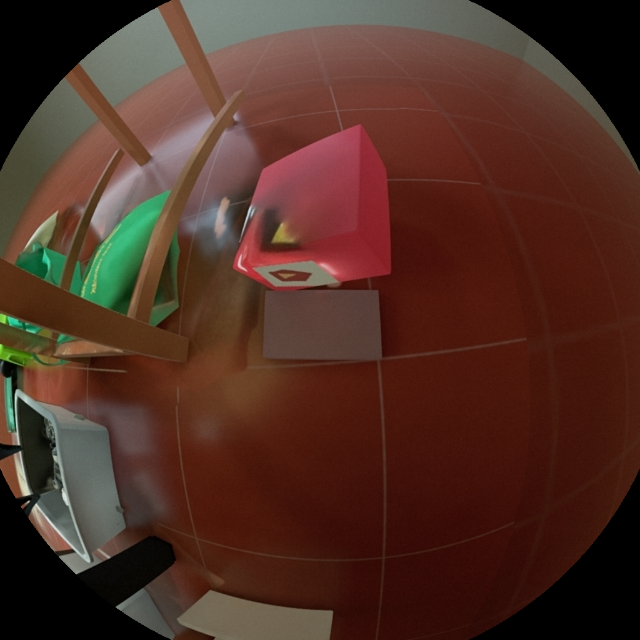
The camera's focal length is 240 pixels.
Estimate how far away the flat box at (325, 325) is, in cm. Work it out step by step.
Physical size ≈ 14.9 cm
Opposite edges: (263, 325), (380, 325)
Size in pixels = 380 - 263 = 117 px
Distance from the camera = focal length × physical size / size in pixels = 240 × 14.9 / 117 = 30.6 cm
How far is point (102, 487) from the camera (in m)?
0.250
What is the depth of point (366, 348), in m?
0.287
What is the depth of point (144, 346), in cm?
24.1
